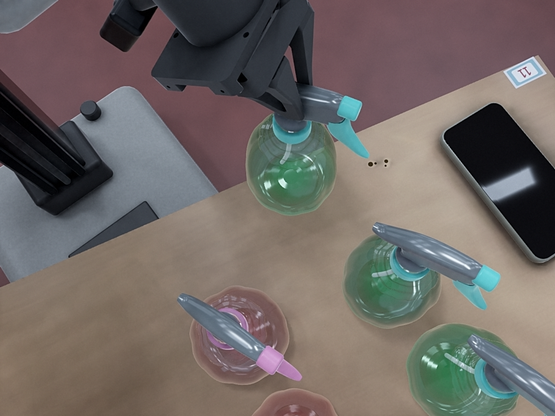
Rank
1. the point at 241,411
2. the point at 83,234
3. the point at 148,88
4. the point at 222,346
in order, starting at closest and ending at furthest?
1. the point at 222,346
2. the point at 241,411
3. the point at 83,234
4. the point at 148,88

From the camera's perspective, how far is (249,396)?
50.1cm

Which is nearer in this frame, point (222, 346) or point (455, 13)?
point (222, 346)

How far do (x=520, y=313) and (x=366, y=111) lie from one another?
0.96 metres

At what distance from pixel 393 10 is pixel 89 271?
1.25 metres

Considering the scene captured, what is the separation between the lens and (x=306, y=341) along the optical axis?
51.3cm

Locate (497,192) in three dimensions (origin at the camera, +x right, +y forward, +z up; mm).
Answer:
(225, 535, 16)

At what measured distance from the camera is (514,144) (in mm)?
549

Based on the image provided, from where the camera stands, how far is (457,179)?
0.55m

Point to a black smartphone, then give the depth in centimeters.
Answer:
(523, 188), 53.5 centimeters

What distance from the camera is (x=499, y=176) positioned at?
0.54m

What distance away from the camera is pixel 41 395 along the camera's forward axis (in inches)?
20.00

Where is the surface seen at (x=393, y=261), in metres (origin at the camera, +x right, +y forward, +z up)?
(0.088, 0.396, -0.040)

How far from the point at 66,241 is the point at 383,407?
842 millimetres

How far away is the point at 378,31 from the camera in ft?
4.82

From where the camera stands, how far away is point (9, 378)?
514 millimetres

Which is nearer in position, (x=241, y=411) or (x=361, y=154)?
(x=361, y=154)

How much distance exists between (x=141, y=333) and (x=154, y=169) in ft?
2.25
